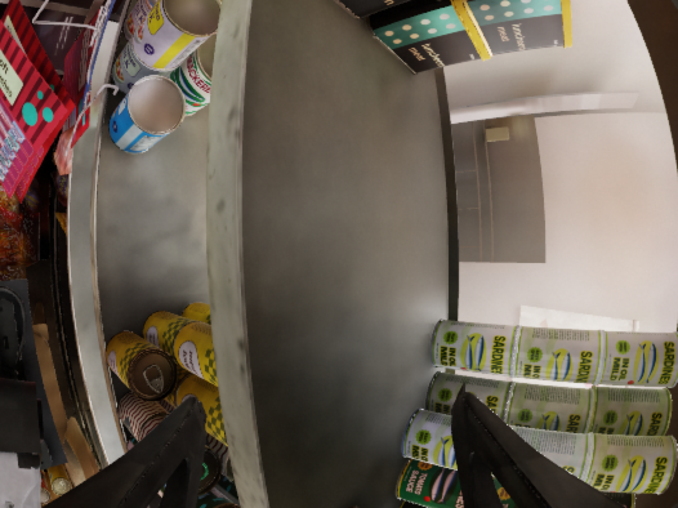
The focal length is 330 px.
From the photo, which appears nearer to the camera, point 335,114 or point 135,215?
point 335,114

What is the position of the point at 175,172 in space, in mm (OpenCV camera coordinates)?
(-218, -111, 397)

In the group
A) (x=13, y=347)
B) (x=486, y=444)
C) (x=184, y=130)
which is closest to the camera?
(x=486, y=444)

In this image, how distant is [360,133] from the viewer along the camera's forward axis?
218 millimetres

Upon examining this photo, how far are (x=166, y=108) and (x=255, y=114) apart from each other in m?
0.240

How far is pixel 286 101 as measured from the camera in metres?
0.161

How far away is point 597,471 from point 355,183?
0.299m

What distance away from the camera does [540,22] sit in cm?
18.5

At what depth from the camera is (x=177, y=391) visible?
0.294 metres

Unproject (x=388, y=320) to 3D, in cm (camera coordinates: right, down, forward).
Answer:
(3.8, 5.1, 24.8)

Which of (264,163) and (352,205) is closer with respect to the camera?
(264,163)

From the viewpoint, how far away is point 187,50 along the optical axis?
0.271m

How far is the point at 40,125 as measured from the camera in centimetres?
30.7

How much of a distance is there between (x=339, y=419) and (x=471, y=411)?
0.446 feet

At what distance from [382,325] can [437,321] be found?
125mm

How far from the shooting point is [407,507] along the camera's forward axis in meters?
0.277

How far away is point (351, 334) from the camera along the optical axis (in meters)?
0.207

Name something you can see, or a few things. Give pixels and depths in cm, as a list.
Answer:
- luncheon meat tin (526, 10): 17.5 cm
- blue white can (147, 114): 28.9 cm
- red striped packets (9, 98): 27.6 cm
- green white sardine can (623, 357): 20.6 cm
